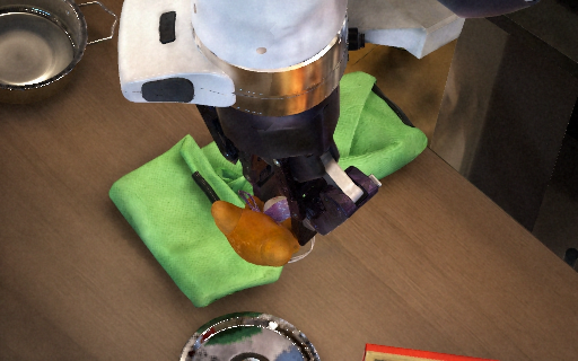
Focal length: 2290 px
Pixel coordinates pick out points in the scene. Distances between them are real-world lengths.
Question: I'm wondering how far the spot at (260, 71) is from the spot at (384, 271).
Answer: Approximately 0.38 metres.

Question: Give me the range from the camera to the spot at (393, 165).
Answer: The depth is 1.63 metres.

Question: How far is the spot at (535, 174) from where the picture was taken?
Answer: Close to 1.93 metres.

